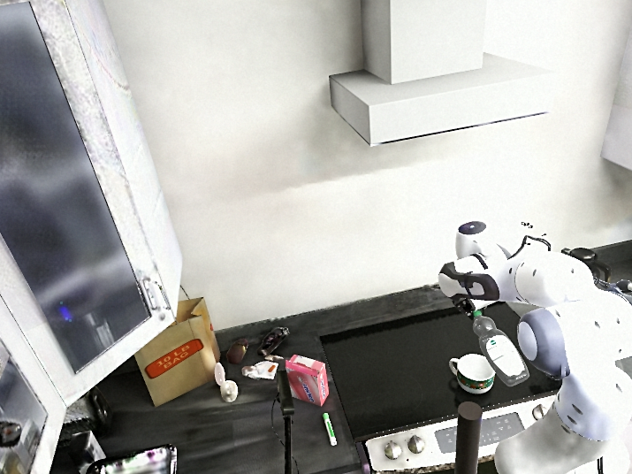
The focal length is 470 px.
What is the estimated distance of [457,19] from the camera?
4.128 ft

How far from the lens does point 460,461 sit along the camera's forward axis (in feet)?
2.437

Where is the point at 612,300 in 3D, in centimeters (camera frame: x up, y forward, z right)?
(-10.9, 80.5, 49.8)

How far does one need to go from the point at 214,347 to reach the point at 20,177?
1059 mm

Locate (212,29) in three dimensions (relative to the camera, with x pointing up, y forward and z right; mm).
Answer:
(591, 1368, -299)

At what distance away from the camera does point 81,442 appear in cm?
139.6

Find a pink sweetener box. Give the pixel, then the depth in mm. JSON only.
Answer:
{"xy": [309, 374], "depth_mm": 1542}

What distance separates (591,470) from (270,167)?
119.8 cm

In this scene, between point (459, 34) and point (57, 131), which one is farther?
point (459, 34)

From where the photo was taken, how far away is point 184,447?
151.0cm

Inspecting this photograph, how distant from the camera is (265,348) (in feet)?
6.015

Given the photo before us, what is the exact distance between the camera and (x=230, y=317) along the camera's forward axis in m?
1.855

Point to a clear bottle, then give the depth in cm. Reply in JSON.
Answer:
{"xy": [496, 353], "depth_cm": 134.8}

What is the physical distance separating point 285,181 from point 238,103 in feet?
1.011

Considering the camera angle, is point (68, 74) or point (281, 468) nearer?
point (68, 74)

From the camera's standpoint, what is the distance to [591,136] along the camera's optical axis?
1.825 metres

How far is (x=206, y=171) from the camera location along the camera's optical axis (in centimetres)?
155.5

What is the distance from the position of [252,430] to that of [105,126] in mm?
1062

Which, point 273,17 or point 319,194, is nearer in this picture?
point 273,17
